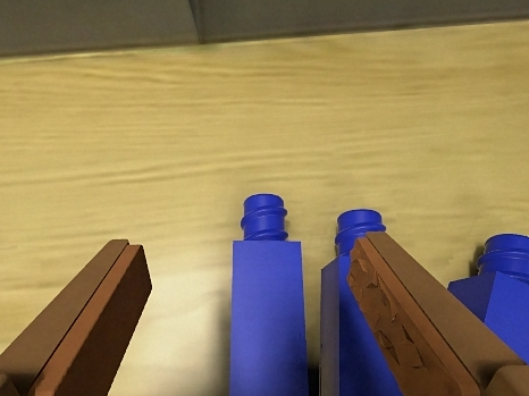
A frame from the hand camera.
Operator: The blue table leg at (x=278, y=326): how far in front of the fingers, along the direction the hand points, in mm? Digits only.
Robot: 31
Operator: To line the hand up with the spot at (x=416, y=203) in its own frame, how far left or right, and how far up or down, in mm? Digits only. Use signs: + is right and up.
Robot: (95, -26)
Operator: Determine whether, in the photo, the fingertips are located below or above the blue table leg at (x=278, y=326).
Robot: above
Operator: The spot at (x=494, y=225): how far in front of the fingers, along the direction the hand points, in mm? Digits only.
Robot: 91
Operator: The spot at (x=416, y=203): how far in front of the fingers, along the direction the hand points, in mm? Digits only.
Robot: 100
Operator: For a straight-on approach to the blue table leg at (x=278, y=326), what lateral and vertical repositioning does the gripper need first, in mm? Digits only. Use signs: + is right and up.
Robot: (14, -51)
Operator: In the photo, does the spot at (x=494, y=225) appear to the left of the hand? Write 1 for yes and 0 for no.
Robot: 0
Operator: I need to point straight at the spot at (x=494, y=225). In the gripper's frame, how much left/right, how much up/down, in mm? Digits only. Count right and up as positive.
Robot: (135, -35)
